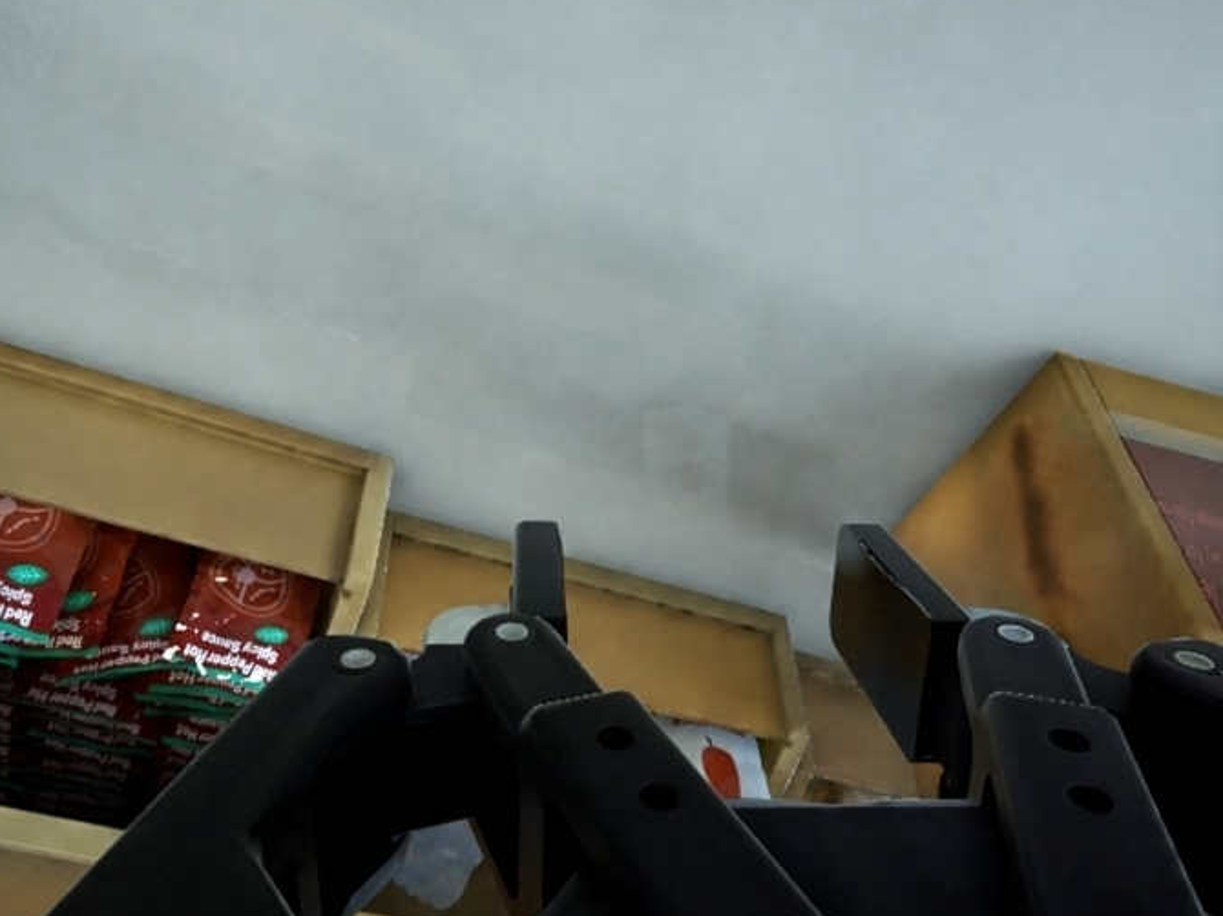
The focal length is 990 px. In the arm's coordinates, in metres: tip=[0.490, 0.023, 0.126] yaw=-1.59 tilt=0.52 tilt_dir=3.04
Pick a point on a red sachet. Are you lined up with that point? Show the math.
Red sachet: pixel (2, 575)
Where the gripper would land: (655, 197)
Gap right in the image: about -0.168 m
Gap up in the image: about -0.080 m
Image right, in the arm's axes = (cos(yaw), sin(yaw)) = (cos(-1.59), sin(-1.59)) = (-0.019, -1.000)
Image up, in the arm's axes = (-sin(yaw), cos(yaw)) = (1.000, -0.019)
Move = gap right * image right + gap up * image up = -0.168 * (-0.019, -1.000) + (-0.080) * (1.000, -0.019) = (-0.077, 0.170) m
Goal = tip + move = (0.490, 0.023) + (-0.077, 0.170) = (0.413, 0.193) m
Distance to move = sqrt((-0.077)^2 + 0.170^2) = 0.187 m
Lined up (within 0.02 m)? 0.187 >= 0.02, so no
